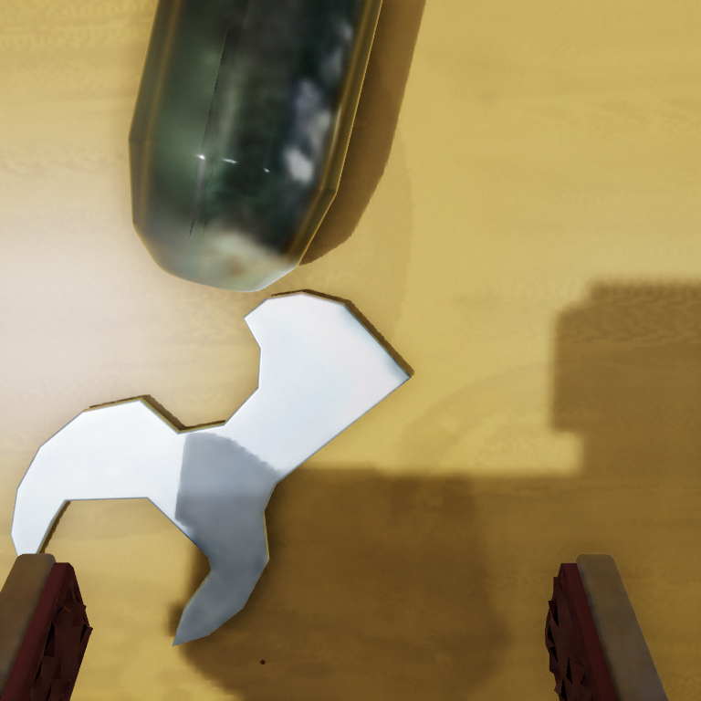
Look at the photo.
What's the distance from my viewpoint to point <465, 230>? Approximately 14.2 centimetres.
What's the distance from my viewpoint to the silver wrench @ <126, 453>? Approximately 14.8 centimetres.
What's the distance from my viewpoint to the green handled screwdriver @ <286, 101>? Approximately 10.8 centimetres.
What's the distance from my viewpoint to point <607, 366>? Approximately 14.6 centimetres.
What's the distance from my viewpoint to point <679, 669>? Approximately 15.9 centimetres.
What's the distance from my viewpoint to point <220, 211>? Approximately 11.0 centimetres.
